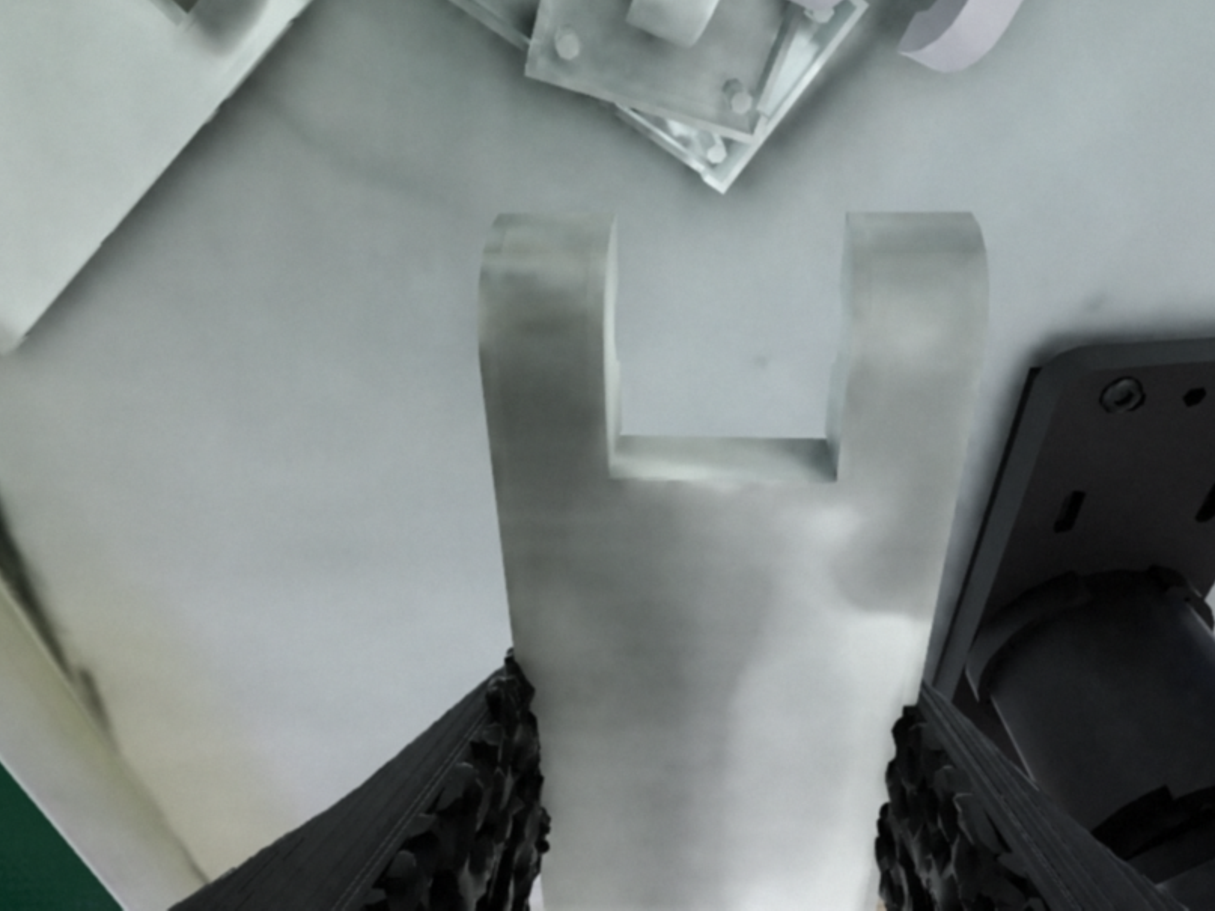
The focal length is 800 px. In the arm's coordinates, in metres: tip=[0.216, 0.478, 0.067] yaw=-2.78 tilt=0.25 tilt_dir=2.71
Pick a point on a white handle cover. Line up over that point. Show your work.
White handle cover: at (967, 26)
Going straight down, the gripper lands at: (642, 299)
Offset right in the picture ≈ 0.053 m
Offset up in the picture ≈ 0.057 m
Picture right, in the arm's axes = (cos(yaw), sin(yaw)) = (cos(-2.78), sin(-2.78)) = (-0.935, -0.354)
Picture up, in the arm's axes = (-sin(yaw), cos(yaw)) = (0.354, -0.935)
Move = offset right * picture right + offset up * picture up = 0.053 * (-0.935, -0.354) + 0.057 * (0.354, -0.935) = (-0.029, -0.072) m
Goal = tip + move = (0.216, 0.478) + (-0.029, -0.072) = (0.187, 0.406) m
Distance to move = sqrt((-0.029)^2 + (-0.072)^2) = 0.078 m
Lined up to begin with (within 0.02 m)? 0.078 >= 0.02, so no
